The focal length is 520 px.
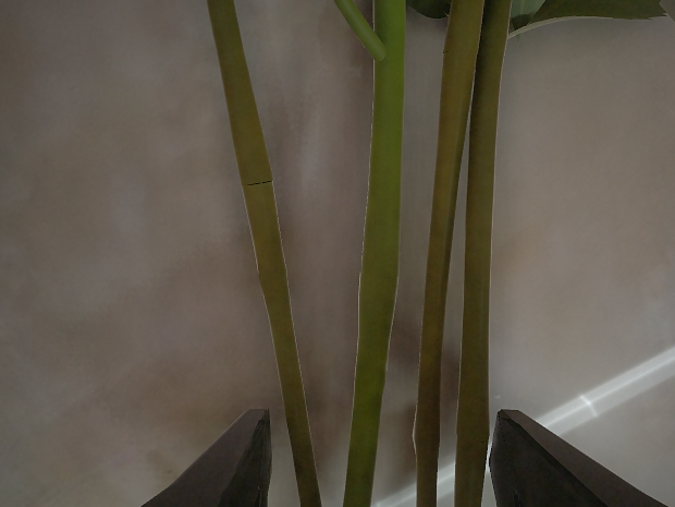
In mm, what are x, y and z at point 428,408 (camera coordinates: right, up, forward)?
(15, -25, 84)

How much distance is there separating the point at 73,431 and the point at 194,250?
0.154ft

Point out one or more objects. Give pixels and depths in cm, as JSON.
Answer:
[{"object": "flower", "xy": [470, 449], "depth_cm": 7.8}]

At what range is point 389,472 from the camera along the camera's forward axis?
110 millimetres

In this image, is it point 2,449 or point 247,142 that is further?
point 2,449

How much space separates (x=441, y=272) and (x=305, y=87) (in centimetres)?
4.5

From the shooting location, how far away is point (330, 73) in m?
0.10

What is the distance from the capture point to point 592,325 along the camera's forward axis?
0.342 feet

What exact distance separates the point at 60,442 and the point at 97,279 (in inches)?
1.43

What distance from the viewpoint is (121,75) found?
9.8 cm

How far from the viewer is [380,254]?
0.249ft

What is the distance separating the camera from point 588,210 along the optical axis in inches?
3.98

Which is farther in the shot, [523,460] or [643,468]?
[643,468]

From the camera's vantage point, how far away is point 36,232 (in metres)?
0.10

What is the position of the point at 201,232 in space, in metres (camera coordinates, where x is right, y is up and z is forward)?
(-0.027, 0.004, 0.102)

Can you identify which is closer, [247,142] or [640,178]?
[247,142]

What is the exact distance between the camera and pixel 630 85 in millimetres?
97

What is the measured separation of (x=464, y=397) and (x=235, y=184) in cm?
5.7
